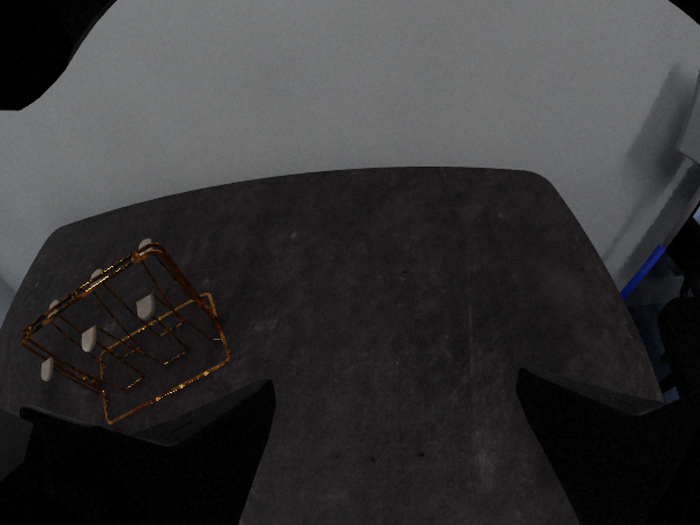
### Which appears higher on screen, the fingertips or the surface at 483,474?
The fingertips are higher in the picture.

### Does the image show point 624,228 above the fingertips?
Yes.

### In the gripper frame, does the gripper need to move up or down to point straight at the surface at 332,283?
Shift down.

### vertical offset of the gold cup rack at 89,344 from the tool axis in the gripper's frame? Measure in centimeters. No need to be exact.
Move the gripper 5 centimeters down.

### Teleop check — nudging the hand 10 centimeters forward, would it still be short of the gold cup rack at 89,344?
yes

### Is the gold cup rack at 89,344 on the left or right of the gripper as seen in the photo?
Hmm, left.

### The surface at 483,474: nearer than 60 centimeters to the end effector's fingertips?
yes

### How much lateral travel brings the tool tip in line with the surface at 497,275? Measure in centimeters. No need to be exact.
About 18 centimeters to the right, I think.

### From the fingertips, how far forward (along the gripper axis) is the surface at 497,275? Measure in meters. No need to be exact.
Looks like 0.35 meters.

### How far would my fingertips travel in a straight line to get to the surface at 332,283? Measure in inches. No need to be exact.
It measures 14 inches.

